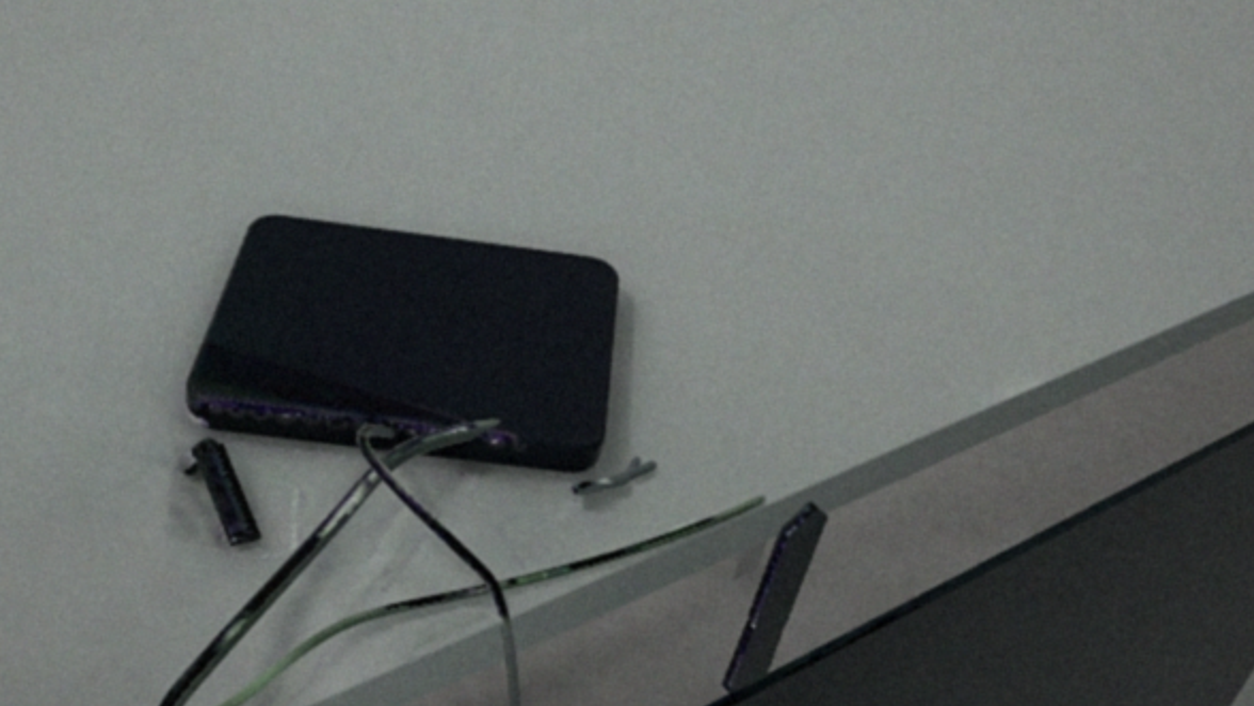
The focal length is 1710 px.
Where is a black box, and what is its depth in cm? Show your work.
Location: (342, 291)
Edge pixels: (211, 318), (611, 366)
Apparent size = √((611 - 211)² + (366 - 318)²) = 403 px
Physical size ≈ 16.6 cm
Distance from the camera = focal length · physical size / apparent size = 1710 · 16.6 / 403 = 70.4 cm
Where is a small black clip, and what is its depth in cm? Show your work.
Location: (229, 512)
Edge pixels: (194, 446), (257, 539)
Apparent size = √((257 - 194)² + (539 - 446)²) = 112 px
Physical size ≈ 4.3 cm
Distance from the camera = focal length · physical size / apparent size = 1710 · 4.3 / 112 = 65.7 cm
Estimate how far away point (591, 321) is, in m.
0.738
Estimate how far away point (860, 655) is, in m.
0.668
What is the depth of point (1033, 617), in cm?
75.8
